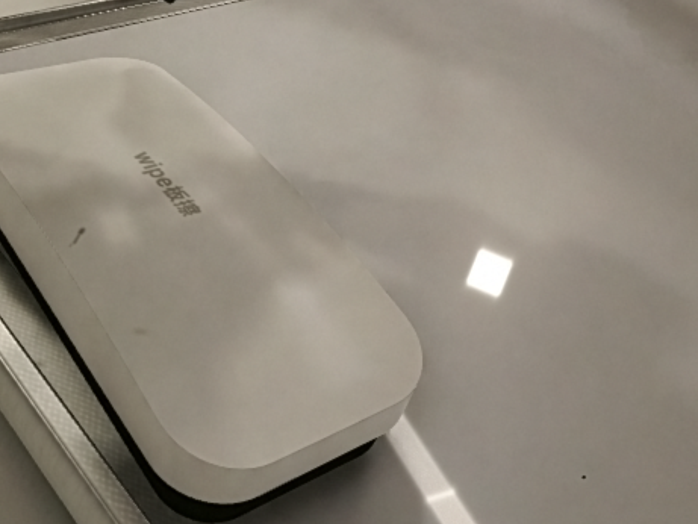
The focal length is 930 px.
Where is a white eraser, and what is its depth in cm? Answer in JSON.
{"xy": [190, 362], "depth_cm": 17.0}
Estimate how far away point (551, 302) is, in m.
0.241
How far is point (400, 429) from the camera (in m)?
0.199
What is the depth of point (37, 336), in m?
0.202
